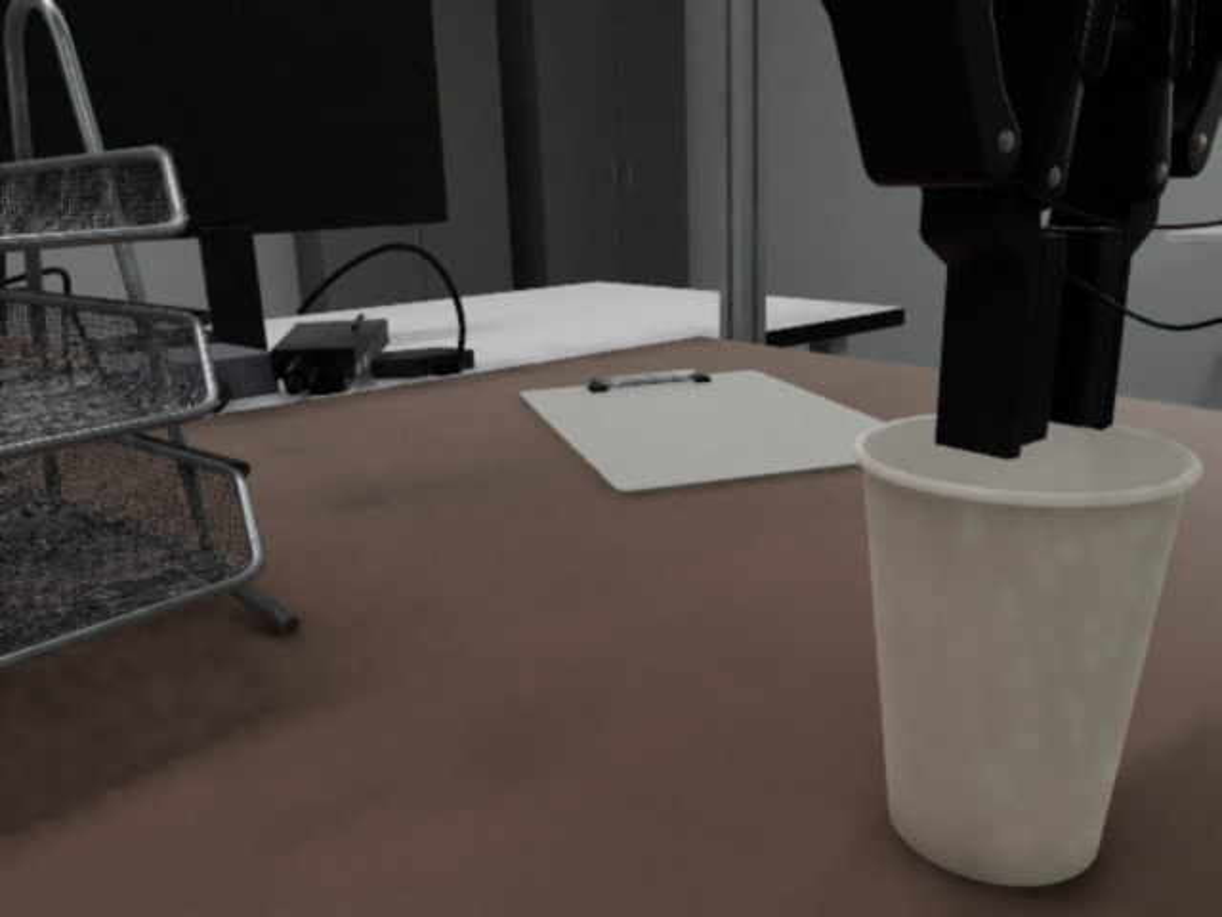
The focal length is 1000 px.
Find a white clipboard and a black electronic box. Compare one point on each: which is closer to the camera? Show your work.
White clipboard: pixel (695, 440), depth ≈ 67.1 cm
Black electronic box: pixel (325, 365), depth ≈ 91.5 cm
Depths: 67.1 < 91.5
Answer: white clipboard
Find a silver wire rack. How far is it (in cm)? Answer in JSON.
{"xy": [67, 426], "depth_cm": 33.1}
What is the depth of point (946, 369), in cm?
22.5
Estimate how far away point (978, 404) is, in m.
0.221
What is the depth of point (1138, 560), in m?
0.218
